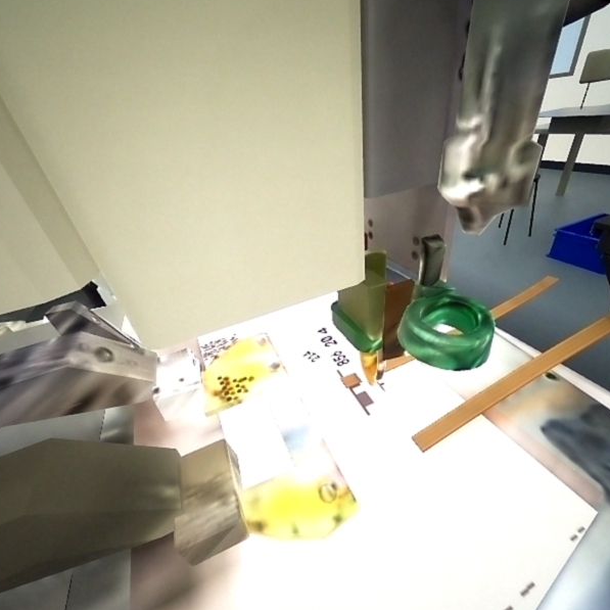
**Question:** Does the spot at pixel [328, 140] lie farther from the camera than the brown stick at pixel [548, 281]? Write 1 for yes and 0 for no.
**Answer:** 0

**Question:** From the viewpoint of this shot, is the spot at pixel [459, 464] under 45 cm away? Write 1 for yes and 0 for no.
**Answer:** 1

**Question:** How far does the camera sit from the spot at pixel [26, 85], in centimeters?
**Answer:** The depth is 9.9 cm.

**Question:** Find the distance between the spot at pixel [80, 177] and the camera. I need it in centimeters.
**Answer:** That's 11.4 cm.

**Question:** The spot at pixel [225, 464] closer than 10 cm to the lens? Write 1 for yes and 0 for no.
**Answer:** 0

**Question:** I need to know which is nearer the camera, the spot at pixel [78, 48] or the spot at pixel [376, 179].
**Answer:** The spot at pixel [78, 48], I think.

